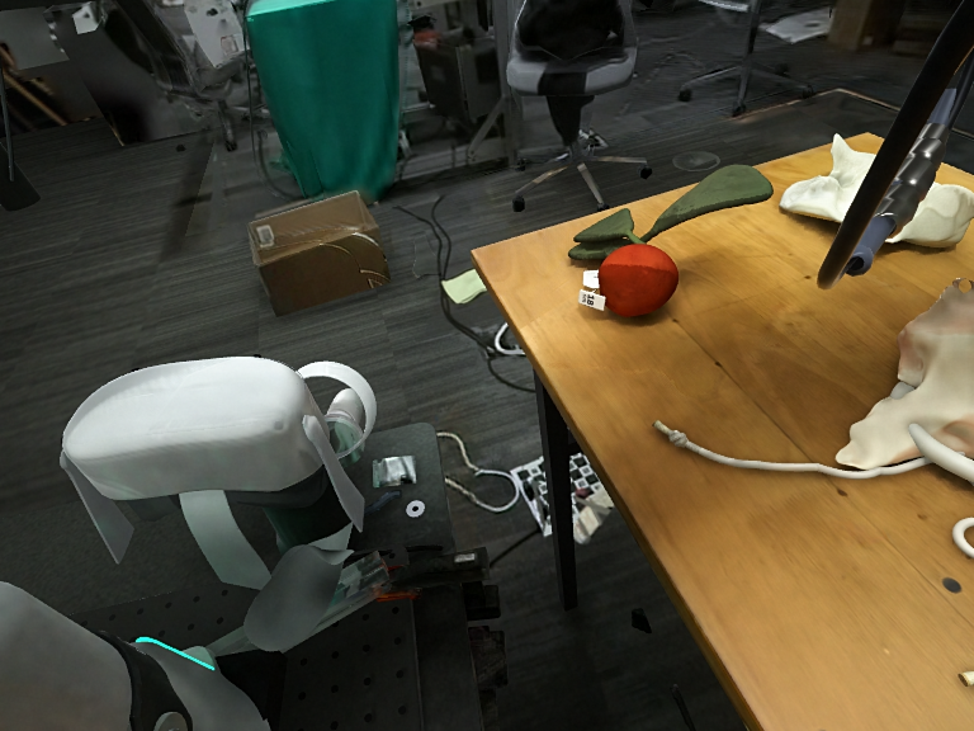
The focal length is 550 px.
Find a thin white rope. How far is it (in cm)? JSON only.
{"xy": [674, 435], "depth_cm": 43.3}
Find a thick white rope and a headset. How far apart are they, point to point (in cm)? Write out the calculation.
Thick white rope: pixel (960, 463), depth: about 37.4 cm
Headset: pixel (259, 439), depth: about 36.9 cm
Difference across the image: about 47.4 cm
Depth difference = 37.4 - 36.9 = 0.5 cm
Total distance = sqrt(difference across the image^2 + depth difference^2) = sqrt(47.4^2 + 0.5^2) = 47.4 cm
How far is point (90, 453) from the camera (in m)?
0.36
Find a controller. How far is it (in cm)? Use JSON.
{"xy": [343, 418], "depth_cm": 52.6}
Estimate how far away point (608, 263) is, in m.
0.52
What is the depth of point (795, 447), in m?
0.42
